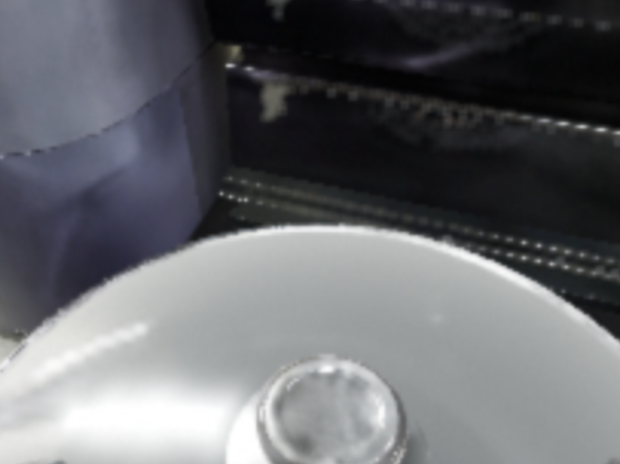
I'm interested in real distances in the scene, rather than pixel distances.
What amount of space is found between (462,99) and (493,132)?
0.027 metres

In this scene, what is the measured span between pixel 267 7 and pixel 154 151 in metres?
0.102

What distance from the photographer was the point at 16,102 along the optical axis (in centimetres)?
24.3

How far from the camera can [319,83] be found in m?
0.350

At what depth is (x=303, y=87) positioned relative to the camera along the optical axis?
13.89 inches

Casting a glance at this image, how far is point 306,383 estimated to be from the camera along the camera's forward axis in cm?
14.4

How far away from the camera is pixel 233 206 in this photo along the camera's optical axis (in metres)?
0.391

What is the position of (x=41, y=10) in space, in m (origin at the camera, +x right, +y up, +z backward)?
(-0.116, 0.092, -0.232)

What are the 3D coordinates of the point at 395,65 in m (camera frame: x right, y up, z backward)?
(0.047, 0.092, -0.320)

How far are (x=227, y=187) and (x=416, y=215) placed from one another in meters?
0.140

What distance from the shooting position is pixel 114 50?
266 mm

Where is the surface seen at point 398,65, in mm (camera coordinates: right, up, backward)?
(49, 92, -319)

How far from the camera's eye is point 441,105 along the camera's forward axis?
336 mm

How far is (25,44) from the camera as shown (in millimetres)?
234

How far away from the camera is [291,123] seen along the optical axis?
1.218 ft
